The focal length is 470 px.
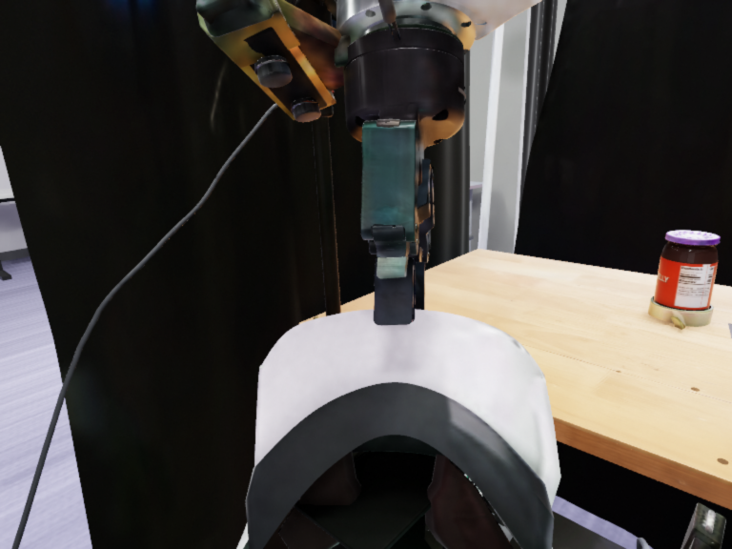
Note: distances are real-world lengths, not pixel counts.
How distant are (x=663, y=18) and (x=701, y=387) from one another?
2.810 ft

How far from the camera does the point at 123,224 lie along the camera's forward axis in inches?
21.70

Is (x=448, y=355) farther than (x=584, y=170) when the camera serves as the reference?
No

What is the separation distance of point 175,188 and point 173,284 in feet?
0.41

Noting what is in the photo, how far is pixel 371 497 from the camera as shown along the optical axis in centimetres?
27.6

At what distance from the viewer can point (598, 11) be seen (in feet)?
3.36

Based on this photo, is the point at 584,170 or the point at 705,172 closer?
the point at 705,172

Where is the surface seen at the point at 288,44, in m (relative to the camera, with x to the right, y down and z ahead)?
(-0.044, -0.132, 0.269)

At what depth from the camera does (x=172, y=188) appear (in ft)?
1.96

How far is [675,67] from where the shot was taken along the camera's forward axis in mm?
1017

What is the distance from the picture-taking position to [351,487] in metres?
0.27

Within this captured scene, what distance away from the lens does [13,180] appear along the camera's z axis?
1.460 feet

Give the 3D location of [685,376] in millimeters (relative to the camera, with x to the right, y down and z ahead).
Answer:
(385, 122, 565)

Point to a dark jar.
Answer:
[690, 285]

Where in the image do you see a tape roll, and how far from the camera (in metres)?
(691, 315), 0.688 metres

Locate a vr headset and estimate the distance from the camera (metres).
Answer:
(441, 366), 0.277 metres

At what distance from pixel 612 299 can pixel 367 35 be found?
0.71 meters

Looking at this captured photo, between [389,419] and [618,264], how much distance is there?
116.7 cm

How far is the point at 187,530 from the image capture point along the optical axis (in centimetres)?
69.5

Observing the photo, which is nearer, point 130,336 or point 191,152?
point 130,336
